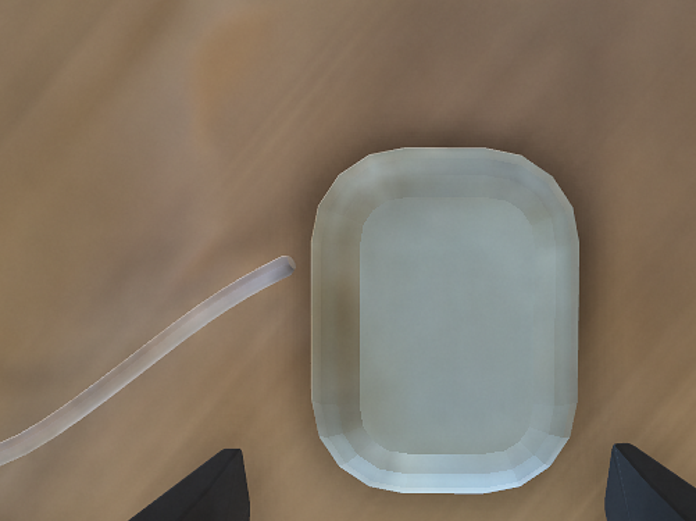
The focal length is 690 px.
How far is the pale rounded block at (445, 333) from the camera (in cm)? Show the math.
Physical span ~ 5.5 cm
Edges: (445, 147), (445, 492)
Span in pixels = 492 - 147 = 345 px
Depth = focal length * physical span / span in pixels = 690 * 5.5 / 345 = 11.0 cm
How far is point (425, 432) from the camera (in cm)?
10.8
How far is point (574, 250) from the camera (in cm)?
11.1
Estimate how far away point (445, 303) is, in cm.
10.8
